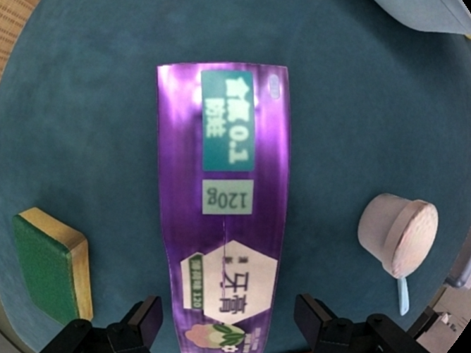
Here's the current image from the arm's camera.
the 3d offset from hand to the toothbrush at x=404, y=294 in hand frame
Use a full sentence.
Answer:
The hand-frame displacement from the fingertips to the toothbrush at x=404, y=294 is 0.214 metres to the right, 0.058 metres down and 0.033 metres forward.
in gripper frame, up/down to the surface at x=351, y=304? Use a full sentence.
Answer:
Seen from the wrist camera, the surface at x=351, y=304 sits off the gripper axis vertically, at 0.043 metres down.
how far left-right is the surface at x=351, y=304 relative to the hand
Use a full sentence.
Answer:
The left/right displacement of the surface at x=351, y=304 relative to the tool tip is 0.126 metres to the right.
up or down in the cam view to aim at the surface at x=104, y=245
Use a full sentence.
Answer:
In the wrist camera frame, the gripper points at the surface at x=104, y=245 by going up.
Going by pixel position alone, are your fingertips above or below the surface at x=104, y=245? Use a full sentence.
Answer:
In the camera image, the fingertips are below the surface at x=104, y=245.
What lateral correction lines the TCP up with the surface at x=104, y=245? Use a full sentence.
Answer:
Measured left/right from the fingertips, the surface at x=104, y=245 sits 0.092 metres to the left.
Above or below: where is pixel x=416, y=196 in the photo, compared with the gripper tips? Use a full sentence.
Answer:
In the photo, pixel x=416, y=196 is above the gripper tips.
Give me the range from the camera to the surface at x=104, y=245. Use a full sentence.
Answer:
The distance between the lens and the surface at x=104, y=245 is 0.125 metres.
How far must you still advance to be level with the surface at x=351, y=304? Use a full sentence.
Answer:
The axial distance from the jaws to the surface at x=351, y=304 is 0.037 metres.
